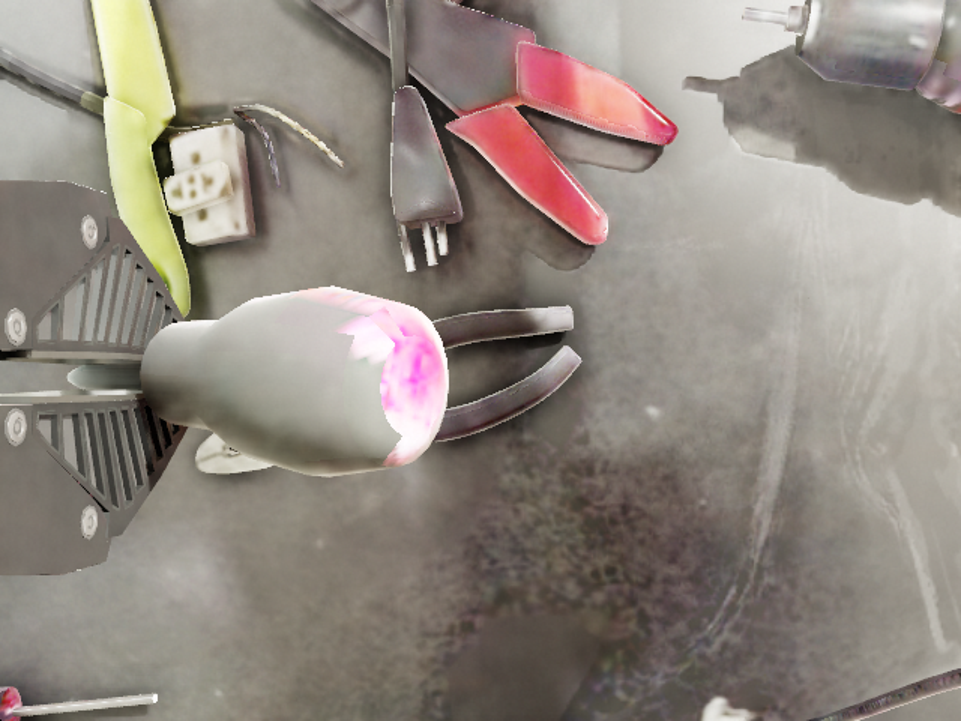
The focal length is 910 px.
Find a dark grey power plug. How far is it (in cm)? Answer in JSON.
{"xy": [413, 203], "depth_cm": 37.9}
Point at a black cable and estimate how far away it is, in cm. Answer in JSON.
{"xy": [71, 95], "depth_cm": 40.0}
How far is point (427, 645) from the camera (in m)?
0.398
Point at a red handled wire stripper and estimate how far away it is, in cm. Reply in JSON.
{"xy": [461, 60], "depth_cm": 38.2}
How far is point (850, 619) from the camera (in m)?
0.389
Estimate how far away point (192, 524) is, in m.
0.403
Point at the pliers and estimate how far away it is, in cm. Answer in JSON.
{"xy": [481, 416], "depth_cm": 38.3}
